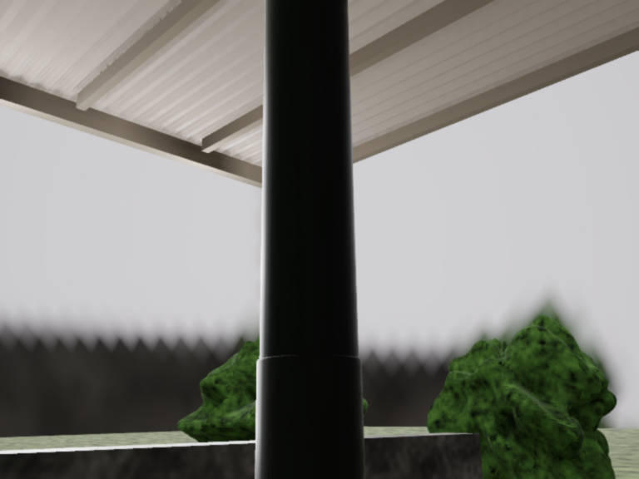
How far is the point at (170, 476) away from the point at (316, 136)?
1) 98.8 cm
2) 356.6 cm
3) 677.6 cm
4) 187.7 cm
1
Going by depth from the camera, is the point at (336, 18) the nearer one relative to the point at (338, 286)?
1) No
2) Yes
1
How far from the point at (336, 18) is the point at (396, 440)?
1) 257.6 cm
2) 523.4 cm
3) 126.8 cm
3
Tell me whether the point at (289, 195) is closer to the camera than the point at (396, 440).
1) No
2) Yes
2
Would the point at (170, 476) be more than 240 cm from the camera in this shot?
1) Yes
2) No
2
How far off is the point at (338, 286) from the point at (317, 371)?
1) 3.6 cm
2) 5.9 cm
1
